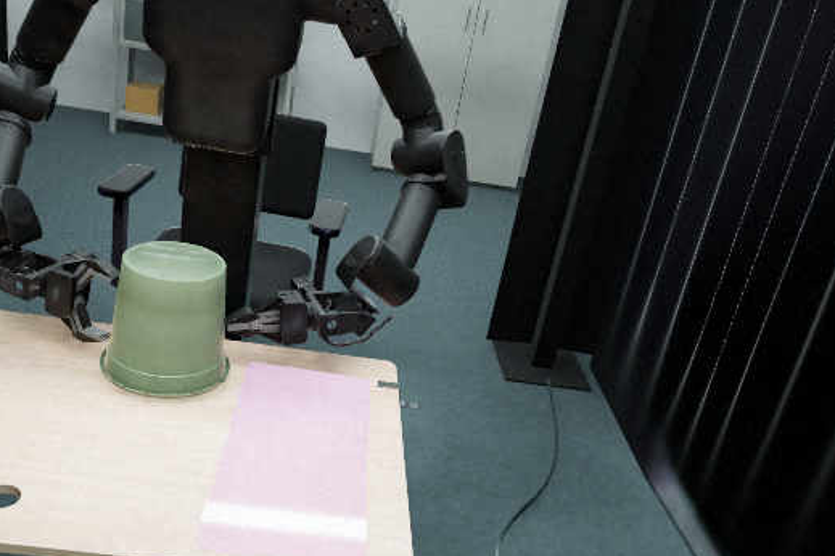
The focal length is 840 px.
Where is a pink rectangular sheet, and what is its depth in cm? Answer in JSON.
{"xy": [282, 429], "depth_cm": 134.6}
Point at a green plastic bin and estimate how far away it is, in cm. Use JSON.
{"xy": [169, 359], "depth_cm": 135.1}
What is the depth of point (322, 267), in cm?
227.8
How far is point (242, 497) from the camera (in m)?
1.178
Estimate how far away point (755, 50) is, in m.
2.264
